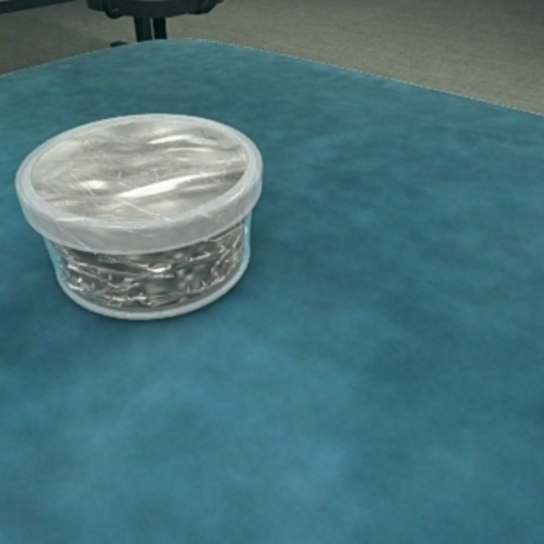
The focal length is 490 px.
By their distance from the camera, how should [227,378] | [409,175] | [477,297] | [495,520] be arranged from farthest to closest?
[409,175]
[477,297]
[227,378]
[495,520]

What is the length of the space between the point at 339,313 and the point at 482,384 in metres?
0.035

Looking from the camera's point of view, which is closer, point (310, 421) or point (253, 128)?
point (310, 421)

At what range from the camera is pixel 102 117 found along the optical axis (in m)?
0.219

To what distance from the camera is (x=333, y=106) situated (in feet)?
0.768

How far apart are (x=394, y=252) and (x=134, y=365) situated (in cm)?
8.2

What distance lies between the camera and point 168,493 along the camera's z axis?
0.088 metres

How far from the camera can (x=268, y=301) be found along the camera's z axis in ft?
0.422

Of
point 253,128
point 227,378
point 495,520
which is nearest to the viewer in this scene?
point 495,520

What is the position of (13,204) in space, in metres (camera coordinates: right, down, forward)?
(-0.088, -0.023, 0.160)

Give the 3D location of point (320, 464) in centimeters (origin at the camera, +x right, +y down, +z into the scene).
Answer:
(0.9, 3.7, 9.5)

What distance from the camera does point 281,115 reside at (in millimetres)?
225

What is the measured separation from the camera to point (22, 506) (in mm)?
85

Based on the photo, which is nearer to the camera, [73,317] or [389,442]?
[389,442]

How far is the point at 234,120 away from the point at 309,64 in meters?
0.090

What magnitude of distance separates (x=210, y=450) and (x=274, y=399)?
18 millimetres

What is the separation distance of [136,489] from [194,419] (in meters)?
0.018

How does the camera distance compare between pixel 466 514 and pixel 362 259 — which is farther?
pixel 362 259

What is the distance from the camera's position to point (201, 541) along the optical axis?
0.271ft

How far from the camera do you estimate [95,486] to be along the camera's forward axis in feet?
0.290

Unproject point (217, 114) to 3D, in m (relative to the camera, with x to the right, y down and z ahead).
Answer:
(-0.025, -0.073, 0.224)

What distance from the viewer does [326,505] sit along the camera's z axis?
89 millimetres

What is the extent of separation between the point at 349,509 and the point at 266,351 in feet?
0.128
